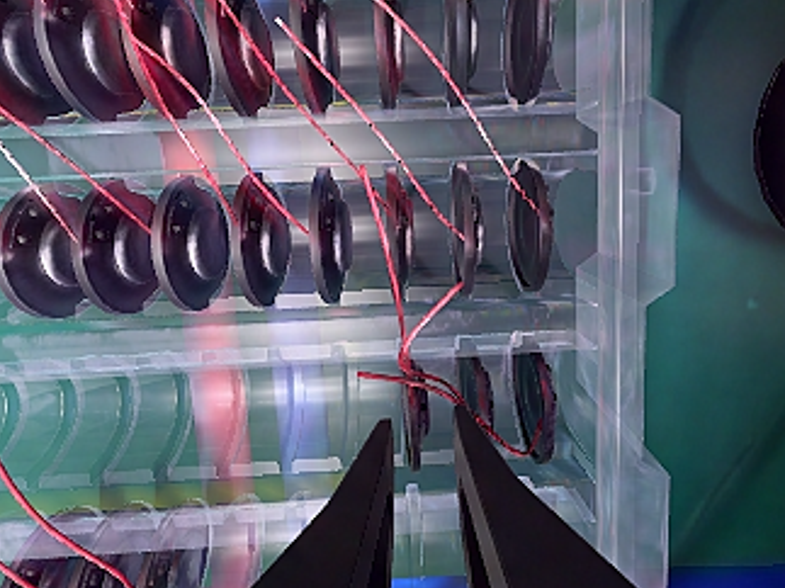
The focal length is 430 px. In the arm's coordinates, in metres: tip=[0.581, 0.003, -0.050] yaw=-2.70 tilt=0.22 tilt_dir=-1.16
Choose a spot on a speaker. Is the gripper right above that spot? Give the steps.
Speaker: at (120, 253)
Going straight down, the gripper lands at: (421, 384)
Error right in the image ≈ -0.082 m
Error up in the image ≈ 0.044 m
Image right, in the arm's axes = (cos(yaw), sin(yaw)) = (cos(-2.70), sin(-2.70)) = (-0.904, -0.427)
Image up, in the arm's axes = (-sin(yaw), cos(yaw)) = (0.427, -0.904)
Move = error right · image right + error up · image up = -0.082 · (-0.904, -0.427) + 0.044 · (0.427, -0.904) = (0.093, -0.005) m
New position = tip + move = (0.581, 0.003) + (0.093, -0.005) = (0.674, -0.002) m
Length of the move = √(0.093² + (-0.005)²) = 0.093 m
Lined up (within 0.02 m)? 0.093 ≥ 0.02, so no
